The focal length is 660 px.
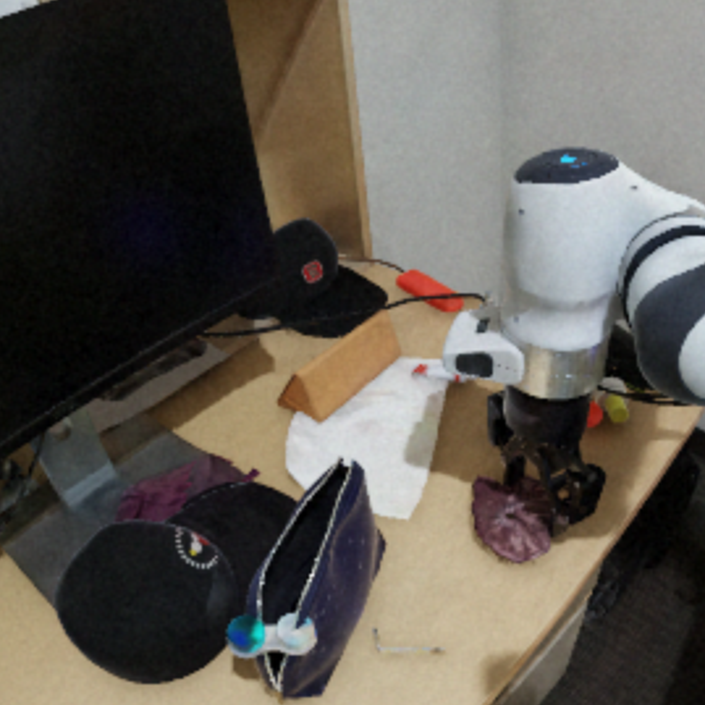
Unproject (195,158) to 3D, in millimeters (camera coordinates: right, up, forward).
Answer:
(-143, 182, 586)

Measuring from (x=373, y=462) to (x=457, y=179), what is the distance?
1.062 m

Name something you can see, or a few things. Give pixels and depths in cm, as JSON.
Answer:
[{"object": "dark blue pouch", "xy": [315, 617], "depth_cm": 46.0}, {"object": "computer monitor", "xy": [53, 134], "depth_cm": 48.4}]

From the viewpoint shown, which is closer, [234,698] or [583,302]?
[583,302]

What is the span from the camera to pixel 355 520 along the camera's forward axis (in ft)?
1.752

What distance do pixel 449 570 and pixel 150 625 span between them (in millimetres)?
275

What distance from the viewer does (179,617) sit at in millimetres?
500

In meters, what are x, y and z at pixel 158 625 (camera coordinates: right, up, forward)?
(-0.160, -0.216, 0.489)

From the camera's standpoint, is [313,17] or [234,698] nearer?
[234,698]

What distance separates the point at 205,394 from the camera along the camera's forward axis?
847 mm

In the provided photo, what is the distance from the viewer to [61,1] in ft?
1.462

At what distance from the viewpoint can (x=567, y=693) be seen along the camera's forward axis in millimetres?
1174

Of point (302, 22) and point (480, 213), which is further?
point (480, 213)

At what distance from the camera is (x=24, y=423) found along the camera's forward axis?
0.542 meters

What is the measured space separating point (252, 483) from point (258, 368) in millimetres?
231

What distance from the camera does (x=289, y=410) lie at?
0.801m

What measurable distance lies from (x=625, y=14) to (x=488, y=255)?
775 millimetres

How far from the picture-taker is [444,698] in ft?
1.571
